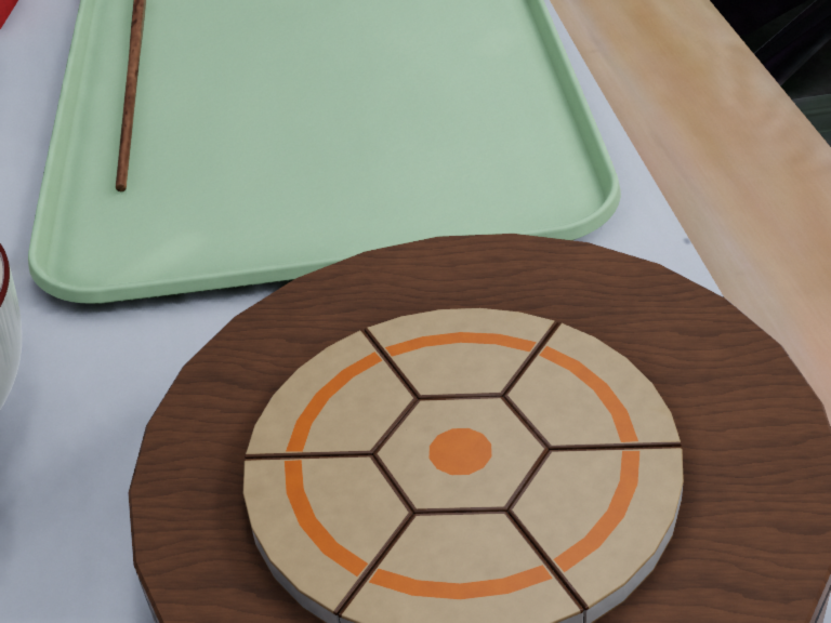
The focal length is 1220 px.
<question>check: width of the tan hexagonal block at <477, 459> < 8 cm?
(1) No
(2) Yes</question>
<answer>(2)</answer>
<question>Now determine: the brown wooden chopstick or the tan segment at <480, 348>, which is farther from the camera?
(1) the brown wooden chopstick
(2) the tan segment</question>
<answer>(1)</answer>
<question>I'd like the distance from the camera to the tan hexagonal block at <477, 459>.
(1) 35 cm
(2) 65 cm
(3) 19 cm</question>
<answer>(1)</answer>
